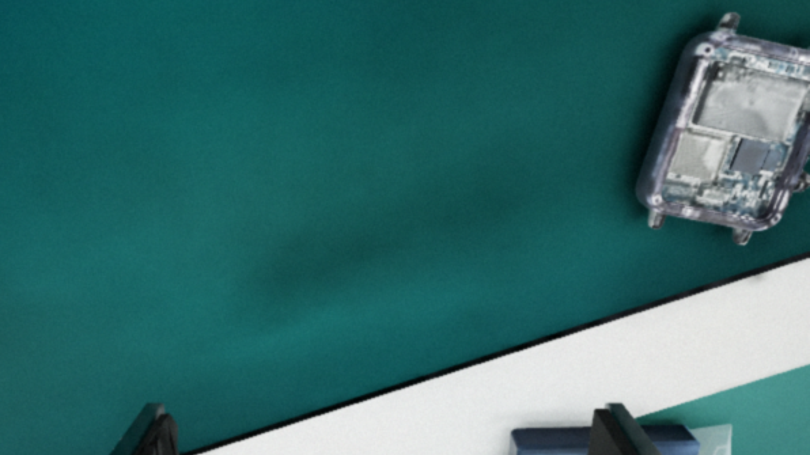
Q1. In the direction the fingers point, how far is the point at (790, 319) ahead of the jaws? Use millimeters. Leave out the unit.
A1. 42

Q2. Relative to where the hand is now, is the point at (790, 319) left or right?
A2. right

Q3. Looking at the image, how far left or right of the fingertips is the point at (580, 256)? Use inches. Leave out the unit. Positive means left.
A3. -2.3

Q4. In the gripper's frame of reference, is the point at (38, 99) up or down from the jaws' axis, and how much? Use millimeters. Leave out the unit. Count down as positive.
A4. -75

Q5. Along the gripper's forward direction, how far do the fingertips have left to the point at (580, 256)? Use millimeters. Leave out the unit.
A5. 43

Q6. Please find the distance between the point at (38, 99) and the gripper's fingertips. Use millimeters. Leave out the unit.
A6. 123

